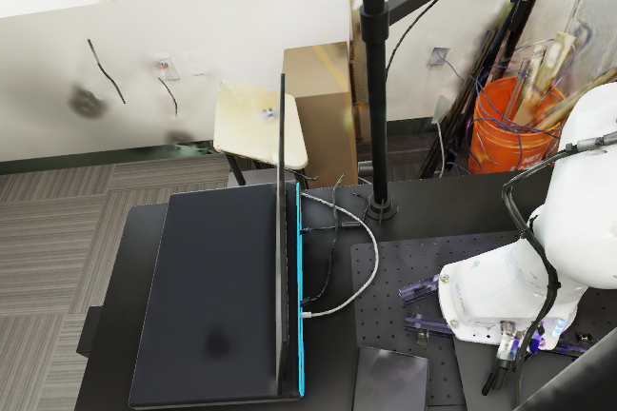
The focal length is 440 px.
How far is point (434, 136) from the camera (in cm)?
205.3
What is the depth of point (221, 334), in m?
0.80
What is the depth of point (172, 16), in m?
1.59
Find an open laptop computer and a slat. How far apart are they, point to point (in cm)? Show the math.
Open laptop computer: at (247, 233), depth ≈ 91.2 cm
Slat: at (554, 52), depth ≈ 156.4 cm
Offset in the image plane ≈ 115.5 cm
Depth offset = 156.4 - 91.2 = 65.2 cm
Straight-line distance = sqrt(offset in the image plane^2 + depth offset^2) = sqrt(115.5^2 + 65.2^2) = 132.6 cm
